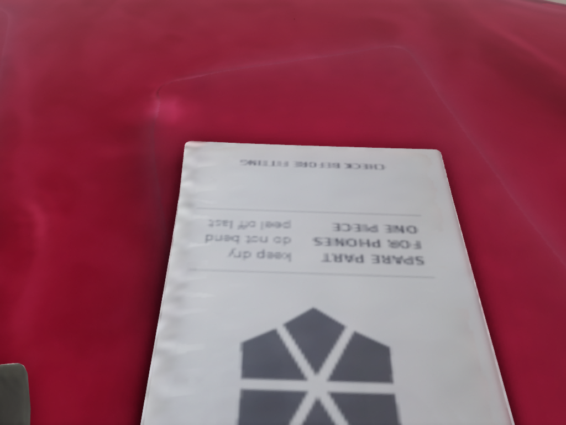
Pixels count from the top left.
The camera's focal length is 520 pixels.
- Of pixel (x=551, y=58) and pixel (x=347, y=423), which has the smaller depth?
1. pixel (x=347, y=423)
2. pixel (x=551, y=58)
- 1. pixel (x=347, y=423)
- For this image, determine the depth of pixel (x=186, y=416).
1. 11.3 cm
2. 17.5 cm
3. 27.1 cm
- 1. 11.3 cm
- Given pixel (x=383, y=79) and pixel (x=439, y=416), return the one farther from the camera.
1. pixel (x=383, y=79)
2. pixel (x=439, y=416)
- 1. pixel (x=383, y=79)
